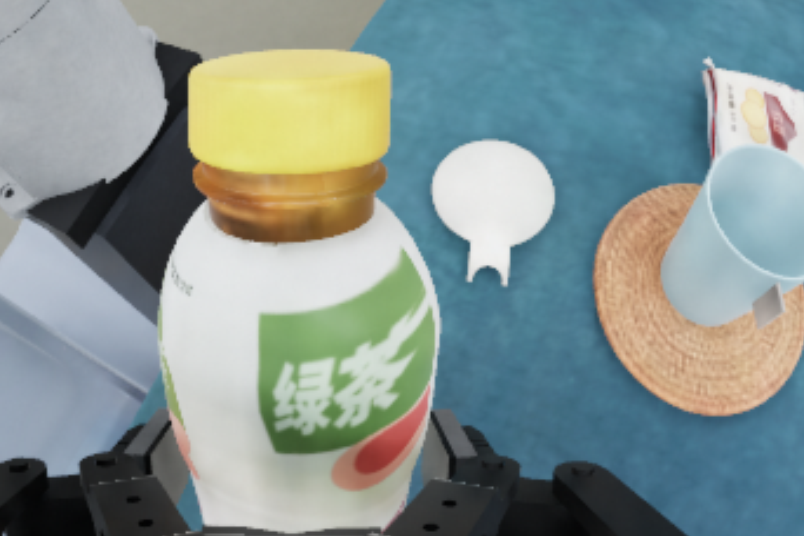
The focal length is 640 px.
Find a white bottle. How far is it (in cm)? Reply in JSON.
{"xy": [257, 360], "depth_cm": 12.0}
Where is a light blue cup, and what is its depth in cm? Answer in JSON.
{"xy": [765, 189], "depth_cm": 30.2}
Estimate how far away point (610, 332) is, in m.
0.358
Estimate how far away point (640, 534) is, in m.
0.094
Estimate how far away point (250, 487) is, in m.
0.138
